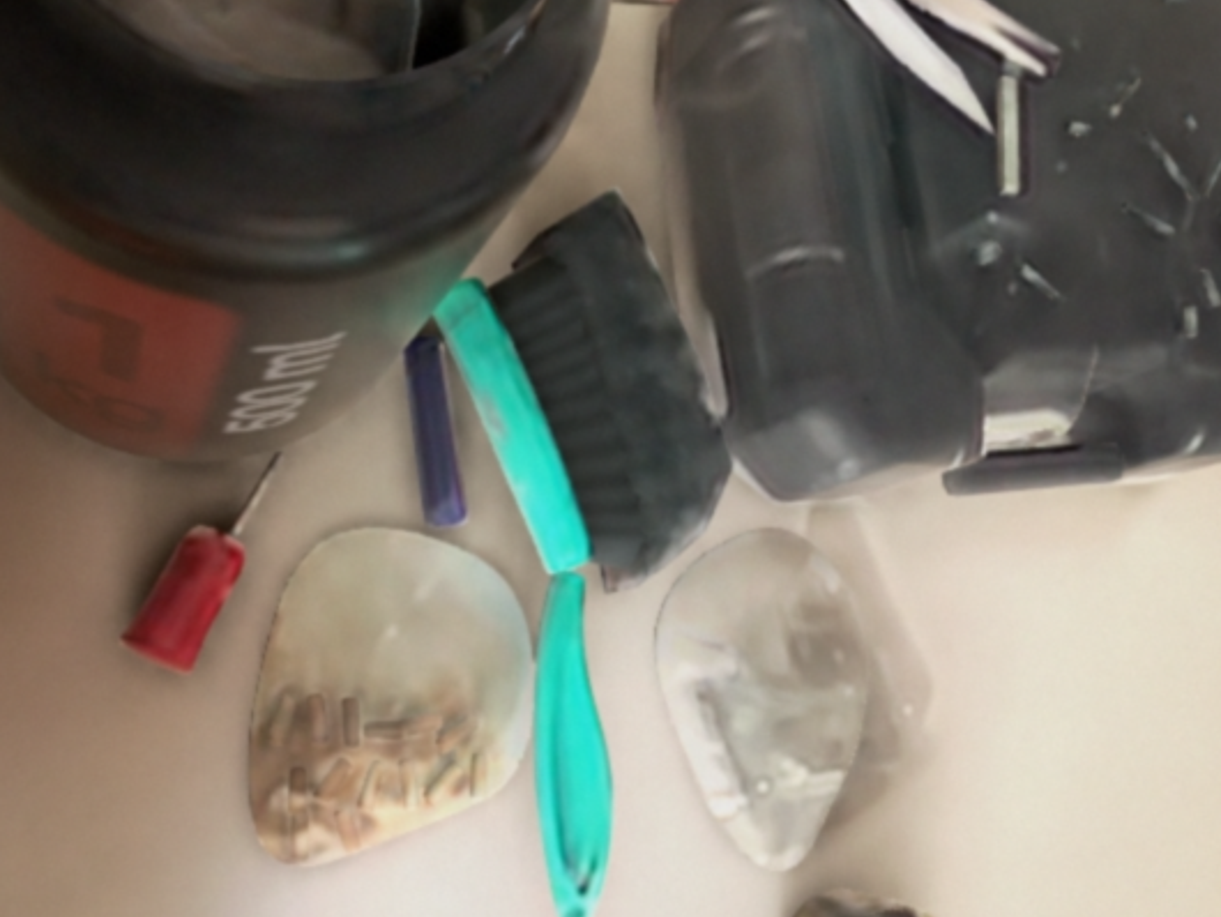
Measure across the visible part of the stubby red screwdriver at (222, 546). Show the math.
Actual size: about 8.0 cm
Endpoints: (151, 660), (281, 454)
Size in pixels = sqrt((281 - 151)^2 + (660 - 454)^2) = 244 px
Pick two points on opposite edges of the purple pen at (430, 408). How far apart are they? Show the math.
Actual size: about 6.6 cm
Endpoints: (420, 336), (447, 527)
Size in pixels = sqrt((447 - 420)^2 + (527 - 336)^2) = 193 px
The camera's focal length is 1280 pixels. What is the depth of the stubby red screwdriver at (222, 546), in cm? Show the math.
Depth = focal length * actual size / size in pixels = 1280 * 8.0 / 244 = 42.0 cm
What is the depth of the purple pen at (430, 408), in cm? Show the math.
Depth = focal length * actual size / size in pixels = 1280 * 6.6 / 193 = 43.8 cm
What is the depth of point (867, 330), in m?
0.384
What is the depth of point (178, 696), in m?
0.410
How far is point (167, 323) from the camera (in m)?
0.283
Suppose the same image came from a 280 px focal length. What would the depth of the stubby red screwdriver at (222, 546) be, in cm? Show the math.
Depth = focal length * actual size / size in pixels = 280 * 8.0 / 244 = 9.2 cm
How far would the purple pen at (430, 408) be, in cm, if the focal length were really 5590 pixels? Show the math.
Depth = focal length * actual size / size in pixels = 5590 * 6.6 / 193 = 191.2 cm
